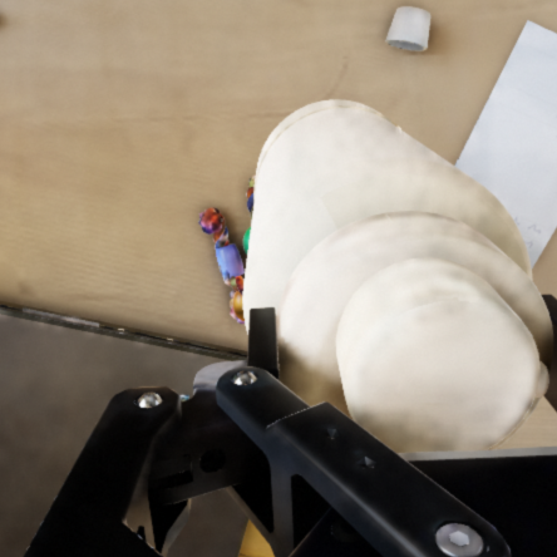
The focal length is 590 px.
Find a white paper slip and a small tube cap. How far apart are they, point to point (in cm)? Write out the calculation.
White paper slip: at (538, 149), depth ≈ 41.7 cm
Small tube cap: at (408, 33), depth ≈ 36.4 cm
Difference across the image ≈ 11.8 cm
Depth difference = 41.7 - 36.4 = 5.3 cm
Straight-line distance = √(difference across the image² + depth difference²) = √(11.8² + 5.3²) = 12.9 cm
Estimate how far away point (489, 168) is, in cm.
42.0
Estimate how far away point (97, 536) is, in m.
0.082
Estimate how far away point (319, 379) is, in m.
0.145
